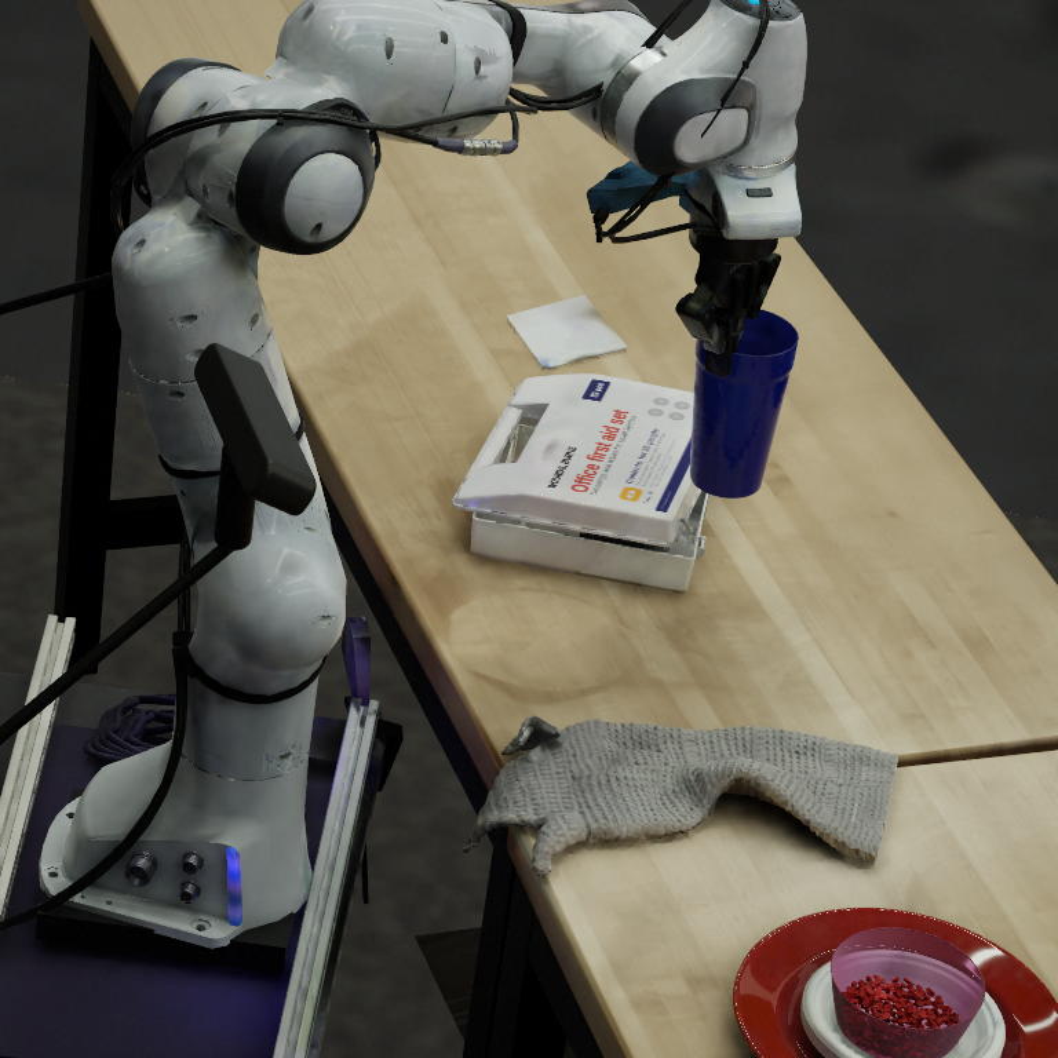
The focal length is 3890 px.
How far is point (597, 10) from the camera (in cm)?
311.6
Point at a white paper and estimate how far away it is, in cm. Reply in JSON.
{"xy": [566, 331], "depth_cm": 381.0}
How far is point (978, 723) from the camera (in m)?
3.343
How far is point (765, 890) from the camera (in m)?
3.116
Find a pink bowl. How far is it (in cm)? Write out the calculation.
Pixel: (949, 969)
Opposite edges: (832, 992), (984, 992)
Apparent span = 984 - 832 = 152 px
Real span: about 12.1 cm
Distance from the camera = focal length * real span / apparent span = 3890 * 12.1 / 152 = 309.7 cm
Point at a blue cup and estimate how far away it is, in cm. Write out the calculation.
Pixel: (737, 434)
Opposite edges: (694, 394), (781, 411)
Apparent span = sqrt((781 - 694)^2 + (411 - 394)^2) = 89 px
Real span: about 7.6 cm
Distance from the camera = focal length * real span / apparent span = 3890 * 7.6 / 89 = 332.2 cm
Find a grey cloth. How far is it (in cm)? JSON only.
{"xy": [790, 773], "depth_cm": 318.7}
